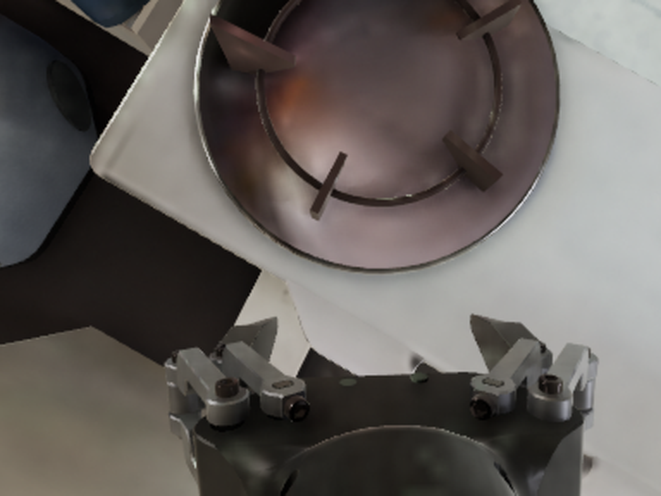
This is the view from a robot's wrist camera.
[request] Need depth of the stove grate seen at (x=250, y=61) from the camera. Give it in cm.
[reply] Maybe 28.9 cm.
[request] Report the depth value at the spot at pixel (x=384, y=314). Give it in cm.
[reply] The depth is 31.1 cm.
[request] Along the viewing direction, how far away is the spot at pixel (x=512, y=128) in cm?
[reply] It's about 30.5 cm away.
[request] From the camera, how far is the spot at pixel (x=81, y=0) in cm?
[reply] Depth: 40.1 cm.
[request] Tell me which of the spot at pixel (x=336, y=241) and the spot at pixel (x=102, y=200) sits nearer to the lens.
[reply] The spot at pixel (x=336, y=241), by the look of it.
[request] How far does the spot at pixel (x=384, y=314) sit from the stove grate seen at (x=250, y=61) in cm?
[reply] 16.9 cm or so.
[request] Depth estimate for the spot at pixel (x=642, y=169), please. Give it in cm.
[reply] Somewhere near 31.0 cm.
